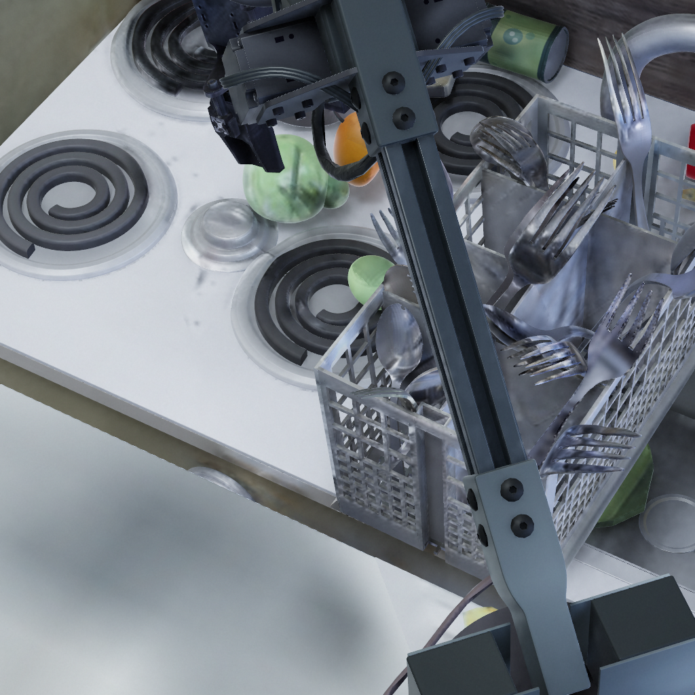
camera depth of the silver fork @ (579, 357) ... 1063 mm.
depth margin the spot at pixel (620, 9) over the spot at pixel (448, 192) ... 531 mm.
dist the spot at pixel (448, 192) to the silver fork @ (579, 357) ... 289 mm.
the spot at pixel (67, 47) depth ... 1382 mm.
